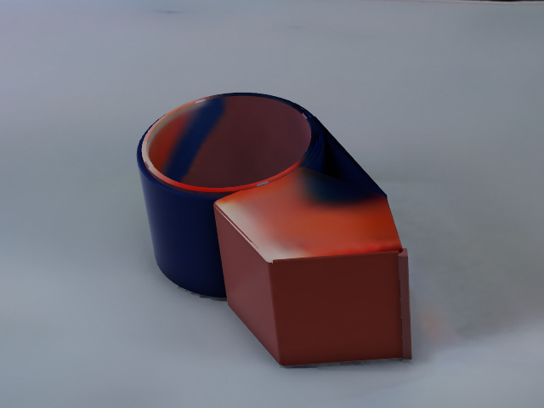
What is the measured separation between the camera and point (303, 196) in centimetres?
54.3

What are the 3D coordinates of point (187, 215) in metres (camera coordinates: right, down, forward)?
(-0.035, 0.005, 0.560)

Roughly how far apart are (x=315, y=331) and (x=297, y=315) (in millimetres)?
11

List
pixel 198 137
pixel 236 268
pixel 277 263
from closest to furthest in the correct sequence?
pixel 277 263, pixel 236 268, pixel 198 137

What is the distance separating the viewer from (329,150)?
0.583 m

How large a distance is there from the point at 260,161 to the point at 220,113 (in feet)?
0.104

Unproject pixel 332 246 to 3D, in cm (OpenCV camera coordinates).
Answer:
(2.3, 1.6, 51.6)

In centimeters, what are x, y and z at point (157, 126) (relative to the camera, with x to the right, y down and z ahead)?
(-5.1, -3.5, 59.5)

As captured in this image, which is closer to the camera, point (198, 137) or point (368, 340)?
point (368, 340)

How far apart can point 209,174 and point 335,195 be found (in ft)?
0.348

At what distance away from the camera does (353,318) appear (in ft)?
1.737

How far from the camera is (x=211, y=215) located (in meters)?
0.555

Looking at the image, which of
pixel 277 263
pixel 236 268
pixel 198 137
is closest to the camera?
pixel 277 263

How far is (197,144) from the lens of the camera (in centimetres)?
62.0

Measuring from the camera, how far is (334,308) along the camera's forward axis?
526mm

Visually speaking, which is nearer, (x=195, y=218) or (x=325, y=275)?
(x=325, y=275)

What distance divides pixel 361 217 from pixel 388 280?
28 millimetres

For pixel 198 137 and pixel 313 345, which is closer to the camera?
pixel 313 345

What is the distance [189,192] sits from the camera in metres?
0.555

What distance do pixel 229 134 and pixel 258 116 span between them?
0.059ft

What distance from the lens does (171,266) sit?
0.588 meters

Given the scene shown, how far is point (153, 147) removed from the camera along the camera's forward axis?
59.3 centimetres
